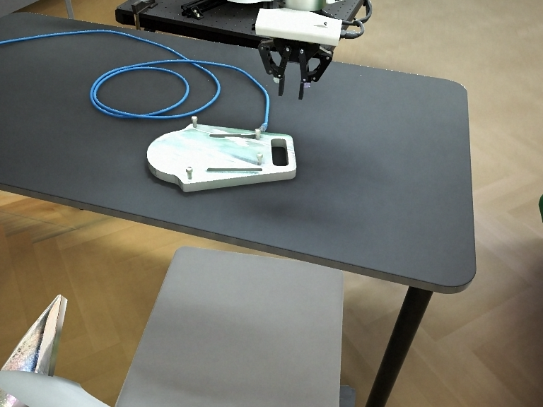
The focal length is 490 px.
Is the spot at (314, 266) nearer the camera than the pale green slab seen at (204, 146) is?
A. Yes
B. No
Answer:
B.
depth check: the blue cable seen at (129, 115) vs the spot at (58, 55), which is farther
A. the blue cable seen at (129, 115)
B. the spot at (58, 55)
Answer:
B.
Can you see whether the spot at (466, 280) or the spot at (42, 391) is farther from the camera?
A. the spot at (466, 280)
B. the spot at (42, 391)
Answer:
A.
Tell me the distance from the viewpoint to the spot at (250, 104).
A. 1.11 m
B. 0.24 m
C. 0.51 m
Answer:
A.
Camera distance of the spot at (114, 141)?
A. 1.96 m
B. 0.49 m
C. 0.98 m
Answer:
C.
Checking: how far is the spot at (36, 167) from my camera right now?
A. 0.42 m
B. 0.91 m
C. 0.19 m
D. 0.09 m
Answer:
B.
Estimate how far the pale green slab seen at (204, 146) lies from the blue cable seen at (129, 115) in the physical scene.
A. 0.35 m
B. 0.12 m
C. 0.21 m
Answer:
C.
